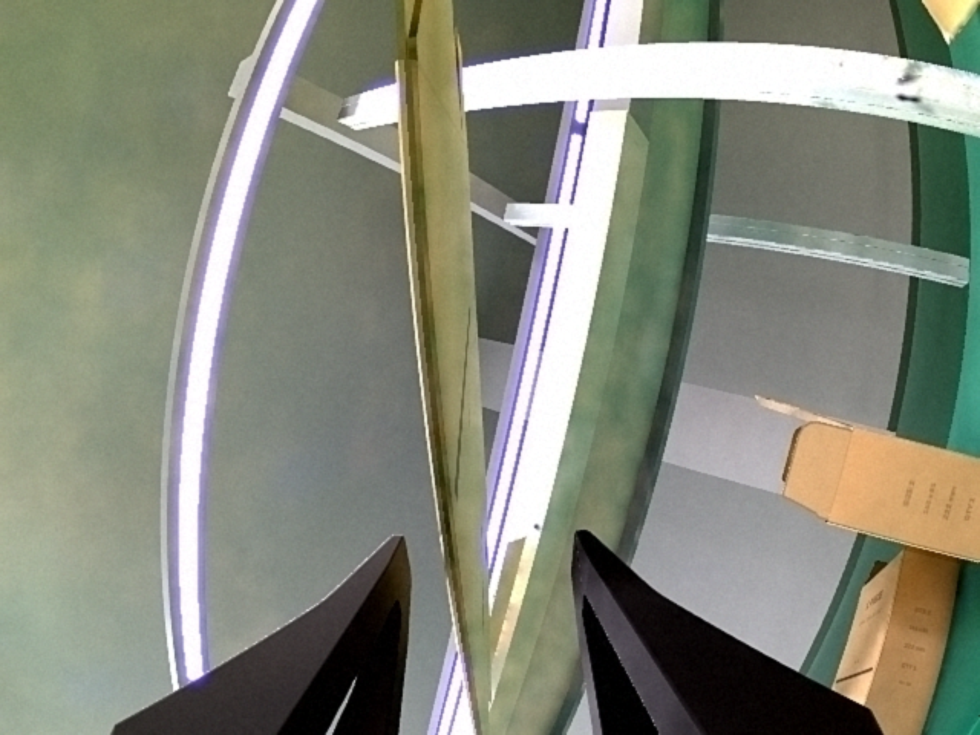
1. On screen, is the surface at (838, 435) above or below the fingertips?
Above
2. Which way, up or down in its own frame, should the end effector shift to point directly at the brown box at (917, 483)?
down
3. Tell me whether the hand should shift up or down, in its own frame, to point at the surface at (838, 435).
down
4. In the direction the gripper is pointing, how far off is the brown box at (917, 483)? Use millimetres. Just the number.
150
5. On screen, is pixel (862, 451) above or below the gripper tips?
Above
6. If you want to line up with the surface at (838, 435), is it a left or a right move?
right
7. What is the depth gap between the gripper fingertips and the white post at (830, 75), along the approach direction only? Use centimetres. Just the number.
26.2
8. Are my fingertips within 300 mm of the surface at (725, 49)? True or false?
False
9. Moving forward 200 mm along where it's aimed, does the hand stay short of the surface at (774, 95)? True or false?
True
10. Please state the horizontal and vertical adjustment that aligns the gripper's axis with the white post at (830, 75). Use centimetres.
27.8 right, 19.3 up
